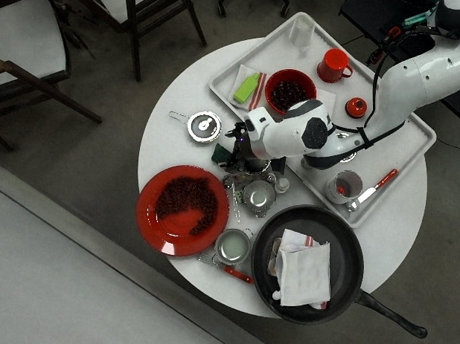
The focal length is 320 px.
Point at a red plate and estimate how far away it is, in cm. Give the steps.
Location: (155, 232)
Edge pixels: (148, 244), (216, 176)
Apparent size = √((216 − 148)² + (244 − 176)²) = 96 px
Actual size ≈ 25.8 cm
Distance = focal length × actual size / apparent size = 320 × 25.8 / 96 = 86.0 cm
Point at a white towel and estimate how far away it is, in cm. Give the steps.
Location: (312, 288)
Edge pixels: (300, 305), (307, 236)
Apparent size = √((307 − 300)² + (305 − 236)²) = 69 px
Actual size ≈ 17.3 cm
Distance = focal length × actual size / apparent size = 320 × 17.3 / 69 = 80.2 cm
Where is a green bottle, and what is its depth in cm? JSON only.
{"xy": [243, 94], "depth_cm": 100.4}
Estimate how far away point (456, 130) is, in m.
1.937
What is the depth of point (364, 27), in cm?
110.0
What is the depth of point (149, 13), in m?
1.472
